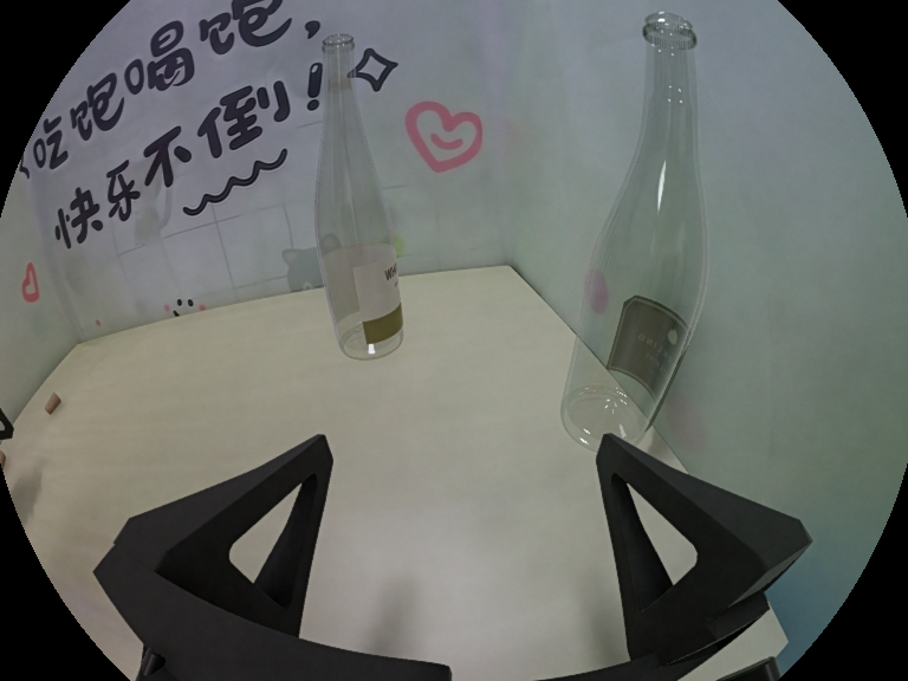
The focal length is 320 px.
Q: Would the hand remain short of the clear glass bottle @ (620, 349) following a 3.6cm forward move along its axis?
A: yes
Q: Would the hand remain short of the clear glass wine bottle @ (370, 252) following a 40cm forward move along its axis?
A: no
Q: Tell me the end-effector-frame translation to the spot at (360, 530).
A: 6.4cm left, 10.3cm down and 2.5cm forward
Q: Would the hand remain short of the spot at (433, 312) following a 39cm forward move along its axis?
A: no
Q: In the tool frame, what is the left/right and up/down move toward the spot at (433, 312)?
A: 3.9cm left and 6.0cm down
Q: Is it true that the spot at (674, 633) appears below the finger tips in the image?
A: yes
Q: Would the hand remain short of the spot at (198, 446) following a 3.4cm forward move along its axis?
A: yes
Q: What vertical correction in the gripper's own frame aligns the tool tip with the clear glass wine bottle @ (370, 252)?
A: 3.7cm up
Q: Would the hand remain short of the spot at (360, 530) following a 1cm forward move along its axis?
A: yes
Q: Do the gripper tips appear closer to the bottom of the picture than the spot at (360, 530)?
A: no
